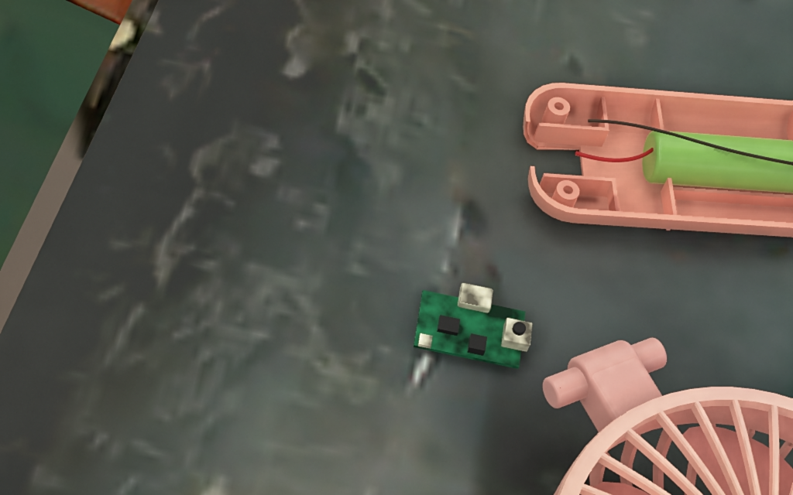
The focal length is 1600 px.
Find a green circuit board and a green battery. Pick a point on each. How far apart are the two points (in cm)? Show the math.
Green circuit board: pixel (464, 319), depth ≈ 39.1 cm
Green battery: pixel (775, 165), depth ≈ 41.8 cm
Gap in the image plane ≈ 9.1 cm
Depth gap = 41.8 − 39.1 = 2.7 cm
Distance = √(gap in the image plane² + depth gap²) = √(9.1² + 2.7²) = 9.5 cm
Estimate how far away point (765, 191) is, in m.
0.43
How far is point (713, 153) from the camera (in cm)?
41.6
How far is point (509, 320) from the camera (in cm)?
38.8
